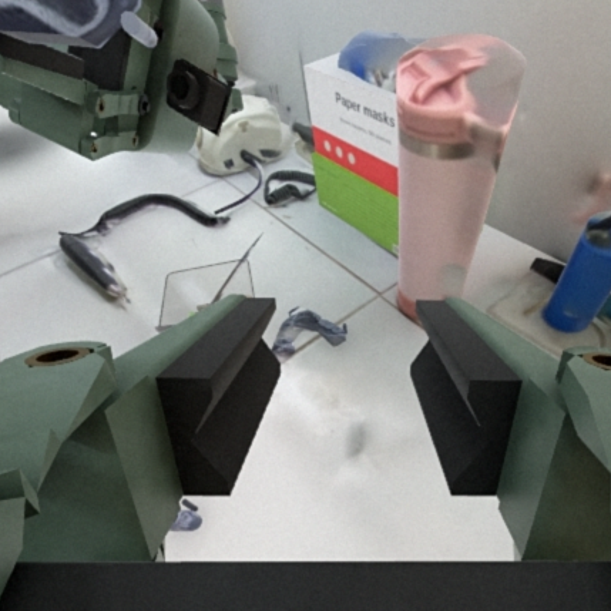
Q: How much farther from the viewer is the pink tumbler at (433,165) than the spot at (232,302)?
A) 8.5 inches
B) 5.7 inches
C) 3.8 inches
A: A) 8.5 inches
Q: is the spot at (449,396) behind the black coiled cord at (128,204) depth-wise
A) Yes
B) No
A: B) No
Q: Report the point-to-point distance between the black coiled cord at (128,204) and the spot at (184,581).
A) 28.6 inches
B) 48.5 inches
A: A) 28.6 inches
